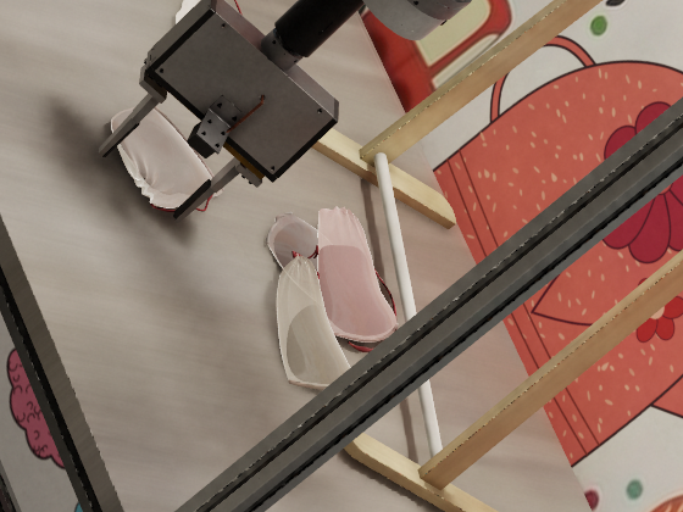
From the camera, how far is the wooden clothesline stand at (432, 488)?
a: 9.13 meters
b: 39.37 meters
c: 18.96 meters
d: 4.40 meters
=> d: 4.40 meters
From the camera, how far is pixel (292, 382)?
a: 1.42 meters
b: 0.81 meters
c: 4.36 meters
d: 2.49 meters
=> c: 4.36 meters
From the camera, how far is the pink fabric pouch at (368, 310)?
a: 18.82 meters
b: 4.50 meters
c: 11.68 meters
d: 7.25 meters
=> b: 4.50 meters
From the camera, how far is pixel (249, 302)?
a: 0.75 meters
b: 4.39 meters
c: 1.35 meters
d: 2.43 meters
=> b: 4.39 meters
From the camera, how far is pixel (1, 6)?
a: 4.39 meters
b: 2.07 meters
=> a: 4.39 meters
From the camera, how far is pixel (264, 131)?
a: 8.85 meters
b: 2.10 meters
c: 4.31 meters
=> c: 4.31 meters
Compute the depth of pixel (239, 391) in camera coordinates.
a: 44.31 meters
b: 4.29 meters
c: 9.34 meters
d: 20.34 meters
=> b: 4.29 meters
